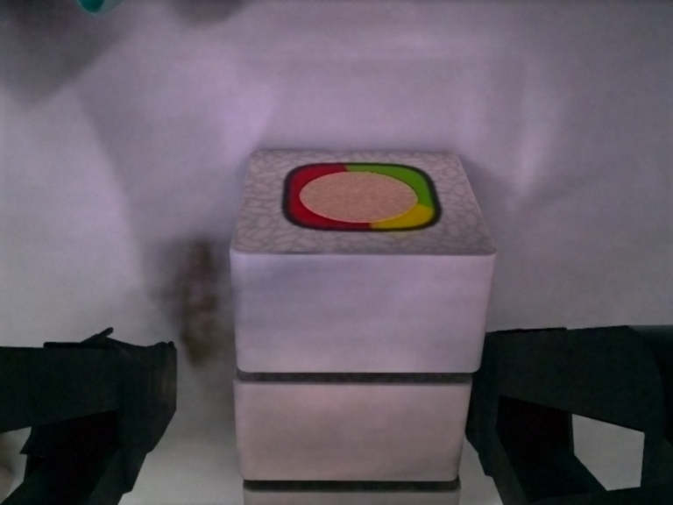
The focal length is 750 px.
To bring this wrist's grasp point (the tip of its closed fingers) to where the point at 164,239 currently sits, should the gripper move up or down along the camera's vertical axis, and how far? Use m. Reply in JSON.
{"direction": "up", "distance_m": 0.023}

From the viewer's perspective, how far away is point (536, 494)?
0.106m

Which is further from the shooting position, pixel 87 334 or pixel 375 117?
pixel 87 334

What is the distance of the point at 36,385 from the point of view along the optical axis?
0.092 m

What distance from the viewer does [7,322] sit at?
0.493ft

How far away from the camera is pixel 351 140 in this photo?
132 millimetres

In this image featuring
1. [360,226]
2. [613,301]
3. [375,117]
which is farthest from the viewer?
[613,301]

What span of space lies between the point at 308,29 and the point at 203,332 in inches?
2.56

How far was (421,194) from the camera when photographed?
0.386 feet

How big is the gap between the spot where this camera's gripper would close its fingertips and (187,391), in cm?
3.1

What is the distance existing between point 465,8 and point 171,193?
6.1cm

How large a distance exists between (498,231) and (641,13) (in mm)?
45

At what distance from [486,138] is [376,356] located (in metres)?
0.047

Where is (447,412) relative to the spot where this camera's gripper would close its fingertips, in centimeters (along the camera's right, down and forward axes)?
(2.2, 0.4, -3.2)

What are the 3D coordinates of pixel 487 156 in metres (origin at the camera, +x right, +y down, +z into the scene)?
(0.027, -0.017, 0.134)

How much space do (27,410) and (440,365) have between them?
0.186 ft

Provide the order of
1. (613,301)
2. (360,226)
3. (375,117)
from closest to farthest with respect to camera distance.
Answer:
(360,226) → (375,117) → (613,301)

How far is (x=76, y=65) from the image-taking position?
12.5 centimetres

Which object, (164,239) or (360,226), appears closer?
(360,226)

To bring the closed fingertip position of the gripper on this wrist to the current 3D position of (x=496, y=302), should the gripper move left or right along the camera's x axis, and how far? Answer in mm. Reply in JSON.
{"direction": "right", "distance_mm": 37}

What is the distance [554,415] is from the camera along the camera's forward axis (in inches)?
4.74

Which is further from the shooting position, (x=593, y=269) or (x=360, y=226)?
(x=593, y=269)

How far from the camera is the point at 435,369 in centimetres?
11.1

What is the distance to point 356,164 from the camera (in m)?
0.128

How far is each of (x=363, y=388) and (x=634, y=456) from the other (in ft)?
0.299

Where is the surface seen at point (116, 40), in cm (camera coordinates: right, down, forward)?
(-3.6, -3.5, 12.3)

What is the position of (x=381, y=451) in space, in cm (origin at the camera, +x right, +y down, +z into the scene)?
(0.7, 3.2, 12.0)
